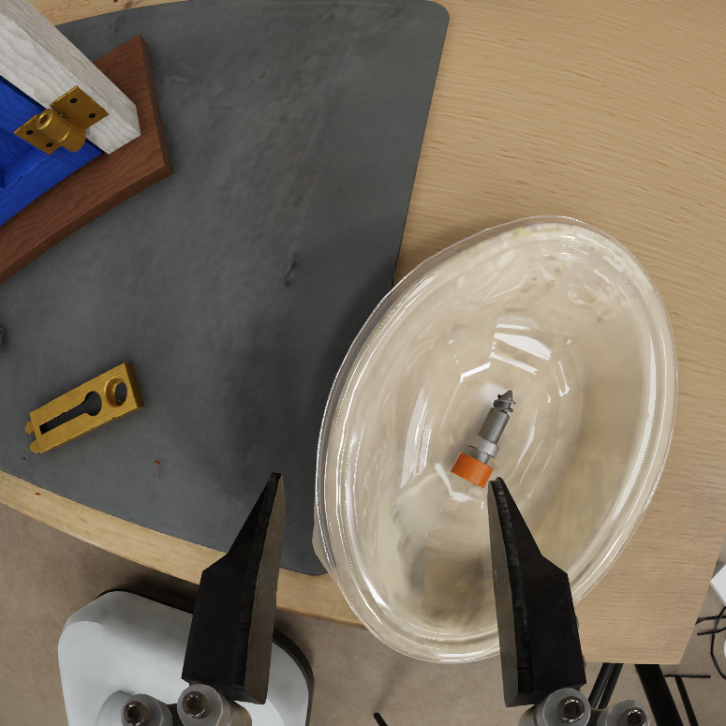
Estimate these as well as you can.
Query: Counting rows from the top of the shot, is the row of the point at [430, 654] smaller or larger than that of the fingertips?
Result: Larger.
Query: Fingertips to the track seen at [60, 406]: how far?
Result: 26.7cm.
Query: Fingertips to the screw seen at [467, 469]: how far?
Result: 12.7cm.
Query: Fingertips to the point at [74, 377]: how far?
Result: 26.9cm.
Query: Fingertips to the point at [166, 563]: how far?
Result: 23.3cm.
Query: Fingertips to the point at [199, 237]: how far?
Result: 22.7cm.
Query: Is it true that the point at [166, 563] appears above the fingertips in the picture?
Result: No.
